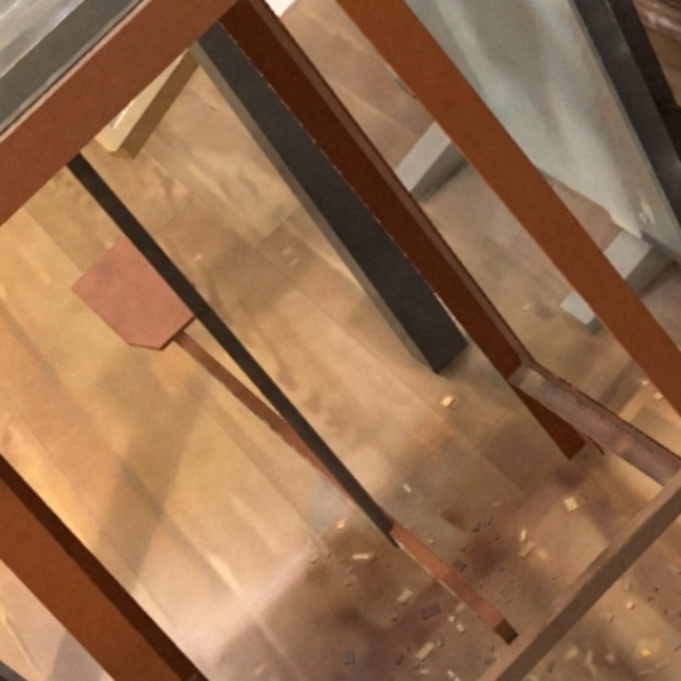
farther target (the surface at 668,327, the surface at 131,299) - the surface at 668,327
the surface at 68,236-the surface at 512,343 closer to camera - the surface at 512,343
the surface at 673,650 depth - 1.48 meters
Distance (the surface at 560,33, the surface at 68,236) - 1.05 meters
the surface at 560,33 range from camera - 1.45 meters
